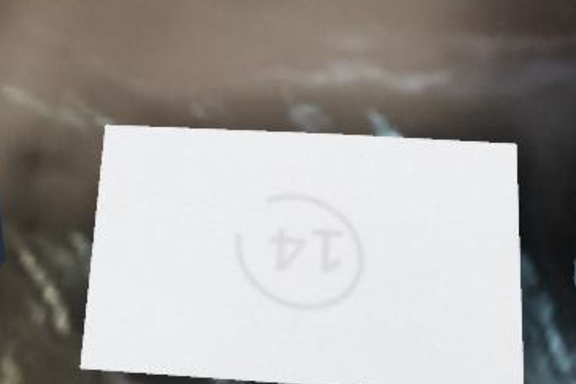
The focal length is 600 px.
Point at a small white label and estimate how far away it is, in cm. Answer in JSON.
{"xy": [380, 270], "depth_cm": 8.3}
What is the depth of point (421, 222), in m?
0.084
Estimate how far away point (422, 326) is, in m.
0.081
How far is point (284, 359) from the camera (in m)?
0.081
